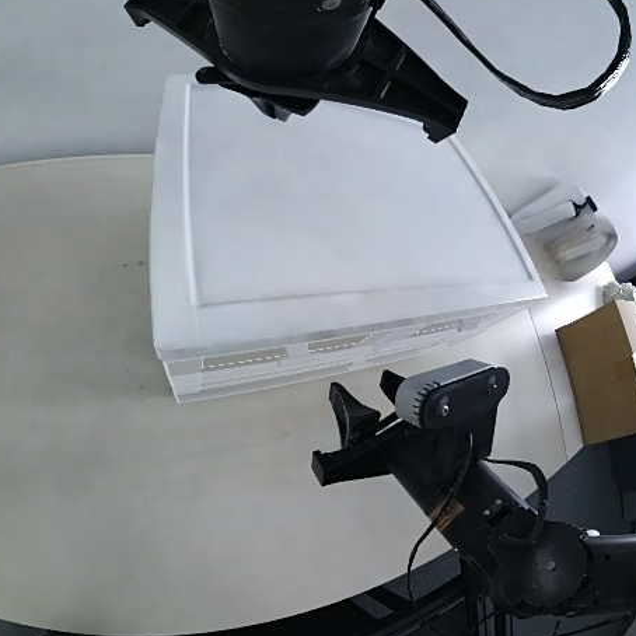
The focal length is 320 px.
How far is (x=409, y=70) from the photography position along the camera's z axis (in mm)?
104

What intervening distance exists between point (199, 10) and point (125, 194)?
0.40 m

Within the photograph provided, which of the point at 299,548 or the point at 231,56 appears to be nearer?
the point at 231,56

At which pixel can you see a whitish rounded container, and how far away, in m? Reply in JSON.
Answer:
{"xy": [563, 236], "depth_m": 0.638}

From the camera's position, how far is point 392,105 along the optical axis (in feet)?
0.34

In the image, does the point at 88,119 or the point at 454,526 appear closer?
the point at 454,526

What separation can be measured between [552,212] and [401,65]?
31.23 inches

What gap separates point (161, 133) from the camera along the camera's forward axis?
171 mm

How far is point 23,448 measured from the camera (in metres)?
0.23

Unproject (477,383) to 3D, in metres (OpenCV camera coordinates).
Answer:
(0.094, 0.039, 0.170)

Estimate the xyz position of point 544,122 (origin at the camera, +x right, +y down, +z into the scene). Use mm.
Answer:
(481, -415, 466)

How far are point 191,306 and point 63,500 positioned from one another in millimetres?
314

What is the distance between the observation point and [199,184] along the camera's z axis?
0.555 feet

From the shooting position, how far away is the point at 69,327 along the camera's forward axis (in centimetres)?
30.4

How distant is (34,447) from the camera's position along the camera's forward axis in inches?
9.27

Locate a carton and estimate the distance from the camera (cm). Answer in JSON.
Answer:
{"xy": [632, 394], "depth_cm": 47.3}

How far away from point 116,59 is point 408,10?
40.0cm

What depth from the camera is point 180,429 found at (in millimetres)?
316

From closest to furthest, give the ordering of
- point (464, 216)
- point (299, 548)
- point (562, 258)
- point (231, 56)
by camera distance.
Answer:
point (231, 56) < point (464, 216) < point (299, 548) < point (562, 258)
